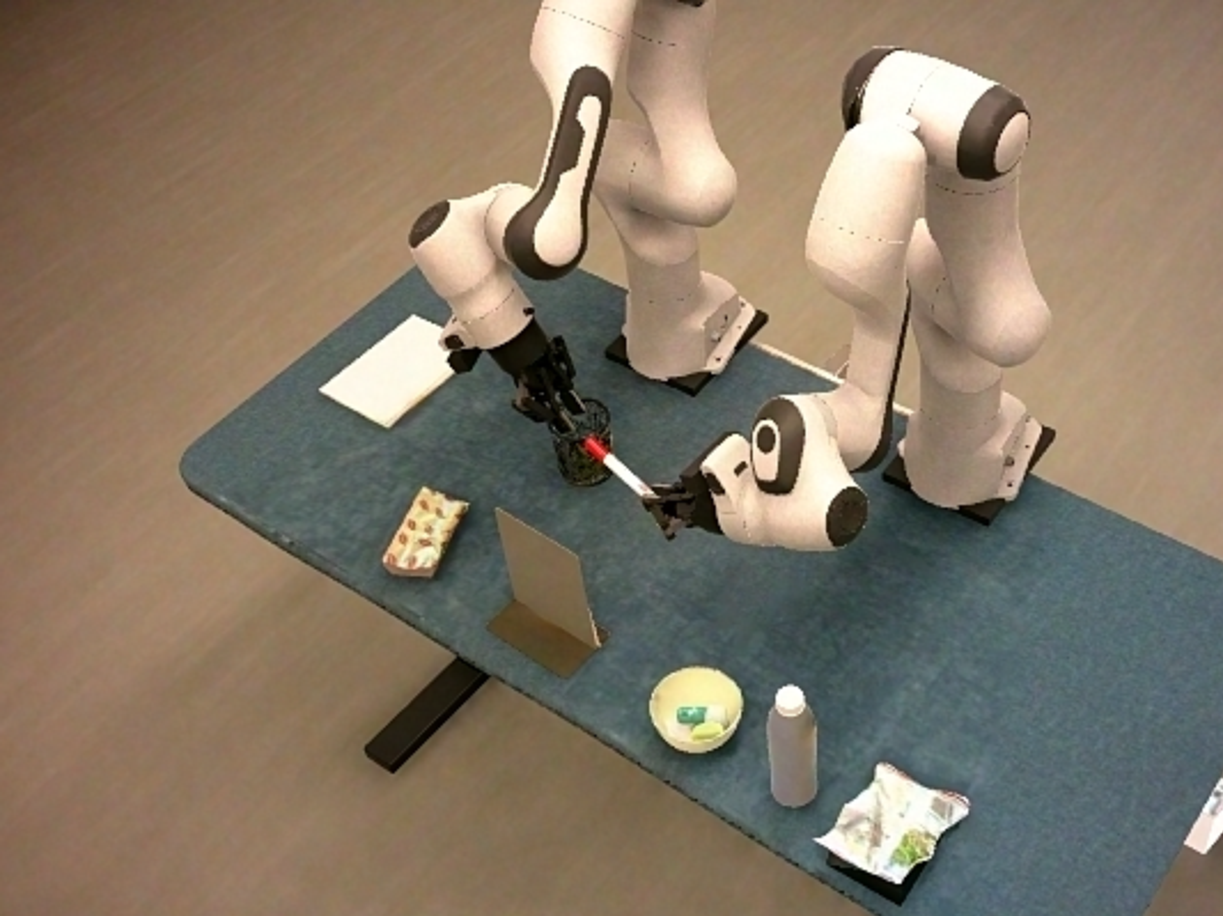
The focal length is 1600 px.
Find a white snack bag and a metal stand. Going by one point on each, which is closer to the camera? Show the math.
White snack bag: pixel (884, 859), depth ≈ 181.6 cm
Metal stand: pixel (547, 611), depth ≈ 212.3 cm
Depths: 181.6 < 212.3
Answer: white snack bag
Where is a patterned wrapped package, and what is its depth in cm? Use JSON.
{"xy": [427, 545], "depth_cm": 220.1}
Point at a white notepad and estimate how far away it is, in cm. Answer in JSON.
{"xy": [411, 375], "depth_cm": 248.0}
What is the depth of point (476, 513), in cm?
228.1
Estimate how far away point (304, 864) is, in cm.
274.4
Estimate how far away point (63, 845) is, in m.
2.794
